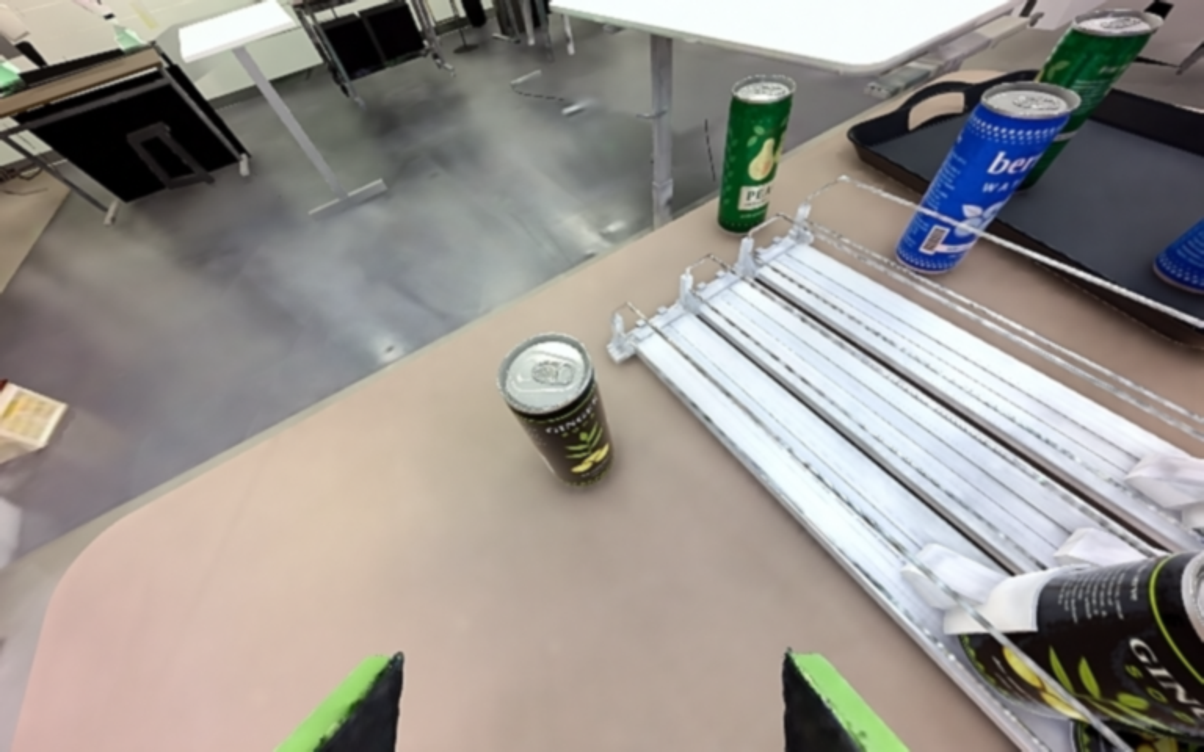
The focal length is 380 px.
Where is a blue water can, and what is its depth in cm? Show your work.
Position in the image: (991, 148)
Edge pixels: (965, 125), (1028, 171)
Size in the image = √((1028 − 965)² + (171 − 125)²) = 78 px
Real size ≈ 5.5 cm
Depth = focal length × real size ÷ size in the image = 380 × 5.5 ÷ 78 = 26.8 cm
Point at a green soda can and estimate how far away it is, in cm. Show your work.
Position in the image: (751, 133)
Edge pixels: (724, 148), (778, 160)
Size in the image = √((778 − 724)² + (160 − 148)²) = 55 px
Real size ≈ 5.2 cm
Depth = focal length × real size ÷ size in the image = 380 × 5.2 ÷ 55 = 35.9 cm
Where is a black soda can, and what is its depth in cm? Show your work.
Position in the image: (568, 398)
Edge pixels: (523, 429), (600, 391)
Size in the image = √((600 − 523)² + (429 − 391)²) = 86 px
Real size ≈ 4.8 cm
Depth = focal length × real size ÷ size in the image = 380 × 4.8 ÷ 86 = 21.2 cm
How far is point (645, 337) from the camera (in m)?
0.34
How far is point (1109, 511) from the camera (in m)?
0.23
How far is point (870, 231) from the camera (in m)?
0.40
